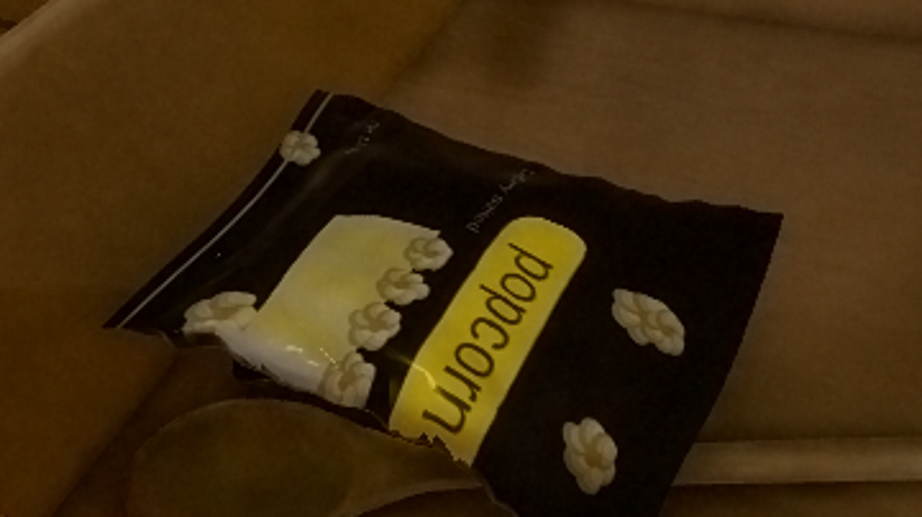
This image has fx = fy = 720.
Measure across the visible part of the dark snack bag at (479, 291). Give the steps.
True span ≈ 15.6 cm
Edges: (262, 169), (706, 418)
Span in pixels = sqrt((706 - 262)^2 + (418 - 169)^2) = 509 px
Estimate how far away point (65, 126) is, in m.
0.202
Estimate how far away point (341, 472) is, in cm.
22.4
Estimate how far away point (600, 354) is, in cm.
19.7
